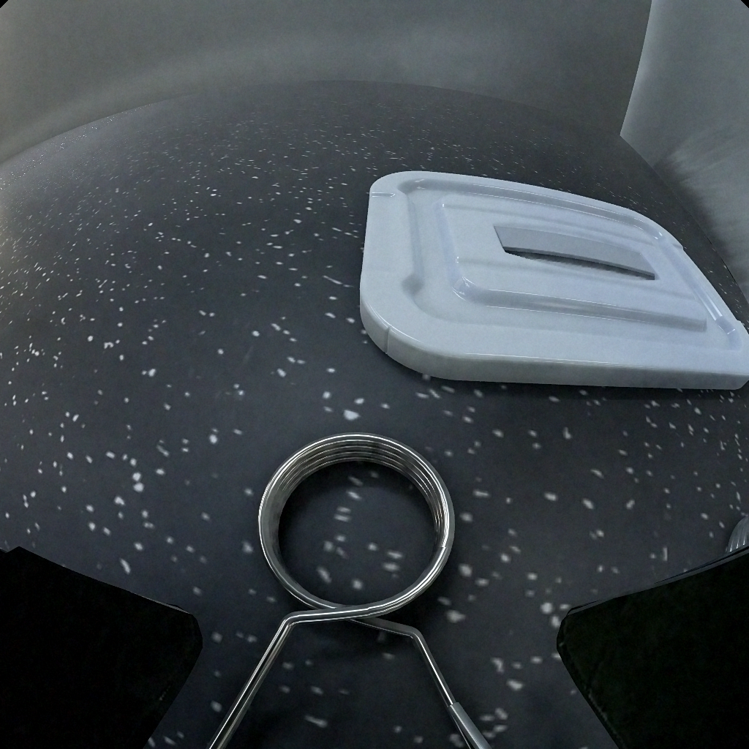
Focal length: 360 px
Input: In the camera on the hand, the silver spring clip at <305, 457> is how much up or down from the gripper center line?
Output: Aligning the fingers with the silver spring clip at <305, 457>, as seen in the wrist camera, takes a vertical move of 0.025 m up.
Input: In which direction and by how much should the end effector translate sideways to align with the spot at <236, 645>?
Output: Seen from the wrist camera, the spot at <236, 645> is offset from the fingertips by 0.044 m to the left.
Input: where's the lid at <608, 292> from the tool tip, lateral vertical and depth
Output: To touch the lid, the robot must shift its gripper 0.132 m to the right, 0.096 m up and 0.111 m forward.
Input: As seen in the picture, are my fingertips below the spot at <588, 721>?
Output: No.
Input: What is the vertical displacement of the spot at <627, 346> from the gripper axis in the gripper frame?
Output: In the wrist view, the vertical jog that puts the tool tip in line with the spot at <627, 346> is 0.064 m up.
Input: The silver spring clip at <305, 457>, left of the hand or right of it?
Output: Measured against the claw, the silver spring clip at <305, 457> lies left.
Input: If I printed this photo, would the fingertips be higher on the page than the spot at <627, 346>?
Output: No.
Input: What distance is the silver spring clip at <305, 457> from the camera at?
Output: From where the picture was taken, the silver spring clip at <305, 457> is about 0.111 m away.
